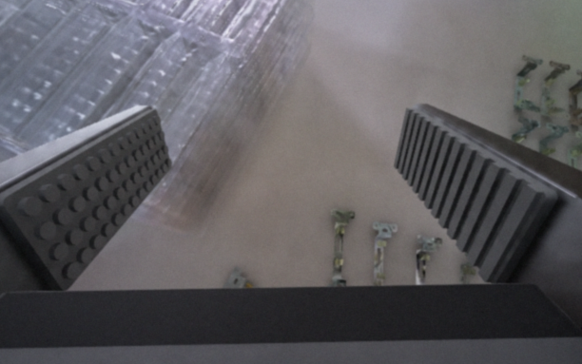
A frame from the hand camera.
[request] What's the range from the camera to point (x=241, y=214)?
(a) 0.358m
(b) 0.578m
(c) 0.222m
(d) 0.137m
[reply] a
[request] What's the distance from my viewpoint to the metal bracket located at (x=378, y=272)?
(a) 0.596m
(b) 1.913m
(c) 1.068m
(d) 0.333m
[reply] d
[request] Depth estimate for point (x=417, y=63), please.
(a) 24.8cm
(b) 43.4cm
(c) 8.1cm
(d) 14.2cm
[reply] b
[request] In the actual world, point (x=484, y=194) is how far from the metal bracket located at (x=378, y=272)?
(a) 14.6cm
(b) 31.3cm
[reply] b
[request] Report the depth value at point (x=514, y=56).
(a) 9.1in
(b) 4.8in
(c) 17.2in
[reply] c
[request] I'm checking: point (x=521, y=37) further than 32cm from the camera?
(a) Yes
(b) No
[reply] a
